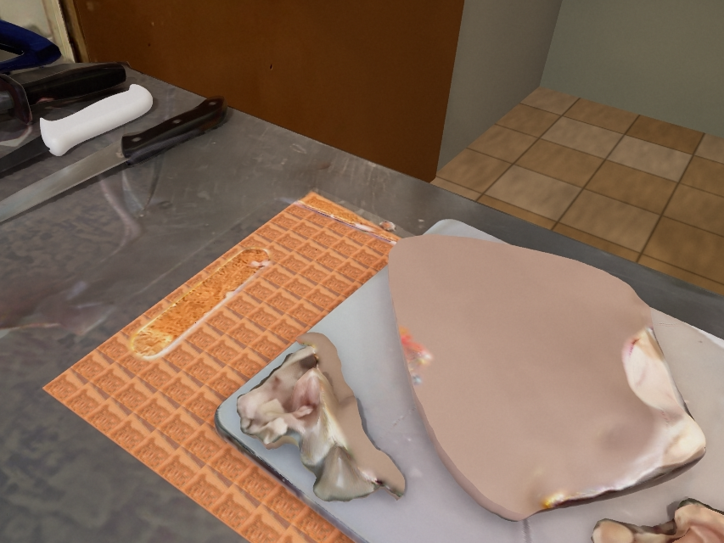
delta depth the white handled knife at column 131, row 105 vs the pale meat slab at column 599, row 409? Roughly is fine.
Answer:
about 0.31 metres
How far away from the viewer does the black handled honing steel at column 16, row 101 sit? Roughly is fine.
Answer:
about 0.64 metres
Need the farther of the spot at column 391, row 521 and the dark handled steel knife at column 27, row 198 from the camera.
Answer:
the dark handled steel knife at column 27, row 198
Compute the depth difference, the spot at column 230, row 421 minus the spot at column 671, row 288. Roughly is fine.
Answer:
about -0.15 metres
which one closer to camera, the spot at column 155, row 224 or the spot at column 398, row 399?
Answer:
the spot at column 398, row 399
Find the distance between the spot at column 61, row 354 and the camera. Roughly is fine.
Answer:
about 0.41 metres
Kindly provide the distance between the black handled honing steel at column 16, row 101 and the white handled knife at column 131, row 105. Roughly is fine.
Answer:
about 0.12 metres
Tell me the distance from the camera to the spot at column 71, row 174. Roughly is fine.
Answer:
about 0.57 metres
